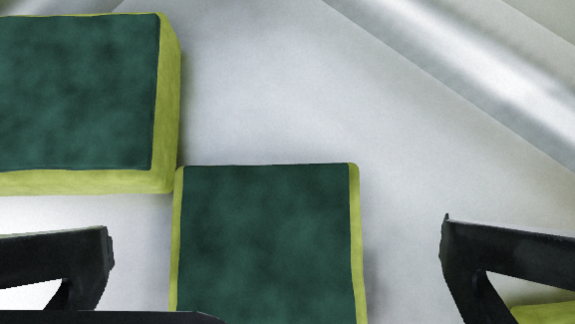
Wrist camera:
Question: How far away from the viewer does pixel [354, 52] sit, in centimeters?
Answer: 17.0 centimeters

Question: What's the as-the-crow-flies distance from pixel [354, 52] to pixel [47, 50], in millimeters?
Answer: 124 millimeters

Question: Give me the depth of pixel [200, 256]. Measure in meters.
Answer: 0.121 meters

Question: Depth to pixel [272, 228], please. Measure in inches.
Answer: 4.8 inches

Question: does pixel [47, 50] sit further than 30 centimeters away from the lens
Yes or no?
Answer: no

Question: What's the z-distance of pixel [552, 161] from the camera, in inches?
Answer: 6.1 inches

